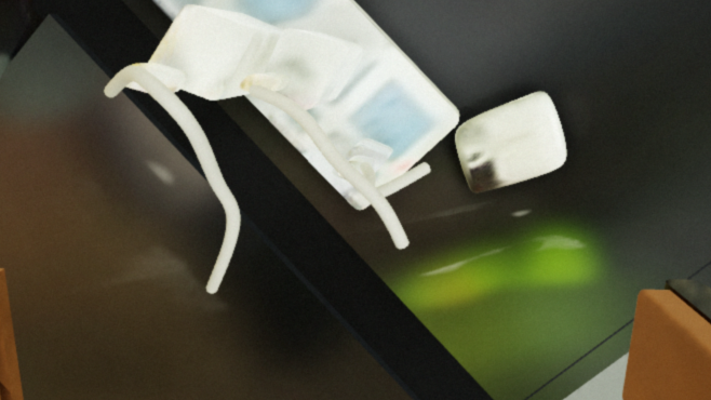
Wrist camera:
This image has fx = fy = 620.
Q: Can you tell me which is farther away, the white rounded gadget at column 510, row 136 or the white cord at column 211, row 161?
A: the white rounded gadget
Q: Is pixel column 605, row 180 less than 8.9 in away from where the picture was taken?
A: no
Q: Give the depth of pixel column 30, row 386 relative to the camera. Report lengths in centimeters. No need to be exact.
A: 44 cm
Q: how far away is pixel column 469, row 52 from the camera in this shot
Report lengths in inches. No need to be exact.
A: 13 in
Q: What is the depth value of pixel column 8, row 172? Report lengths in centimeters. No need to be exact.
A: 40 cm
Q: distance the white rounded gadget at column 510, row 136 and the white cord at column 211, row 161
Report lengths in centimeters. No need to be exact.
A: 17 cm
